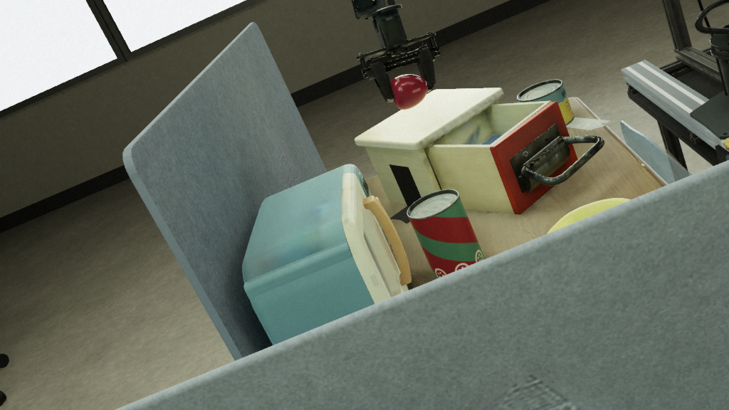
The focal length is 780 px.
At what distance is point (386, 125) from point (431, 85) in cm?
10.8

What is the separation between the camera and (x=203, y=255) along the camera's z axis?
63.2 cm

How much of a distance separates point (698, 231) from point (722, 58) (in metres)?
0.44

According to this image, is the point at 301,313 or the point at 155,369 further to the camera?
the point at 155,369

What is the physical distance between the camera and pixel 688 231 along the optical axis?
48.7cm

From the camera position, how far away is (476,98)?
97.6cm

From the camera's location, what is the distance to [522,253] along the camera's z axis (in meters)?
0.48

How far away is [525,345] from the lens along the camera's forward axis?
51.6 cm

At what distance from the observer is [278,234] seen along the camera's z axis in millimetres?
675

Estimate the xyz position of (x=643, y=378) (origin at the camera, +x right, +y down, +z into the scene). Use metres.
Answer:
(0.192, 0.119, 0.534)

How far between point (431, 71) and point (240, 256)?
366mm

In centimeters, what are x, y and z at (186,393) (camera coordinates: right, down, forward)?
(-11.6, 12.2, 50.4)

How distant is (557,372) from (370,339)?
133mm

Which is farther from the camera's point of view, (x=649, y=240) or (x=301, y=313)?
(x=301, y=313)

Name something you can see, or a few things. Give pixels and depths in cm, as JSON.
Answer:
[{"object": "red toy fruit", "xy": [409, 85], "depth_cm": 93.1}, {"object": "open drawer", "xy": [530, 128], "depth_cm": 87.0}]

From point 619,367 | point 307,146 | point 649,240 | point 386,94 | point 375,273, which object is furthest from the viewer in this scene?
point 307,146

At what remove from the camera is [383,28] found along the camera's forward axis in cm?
94.0

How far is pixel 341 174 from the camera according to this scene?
2.493 feet
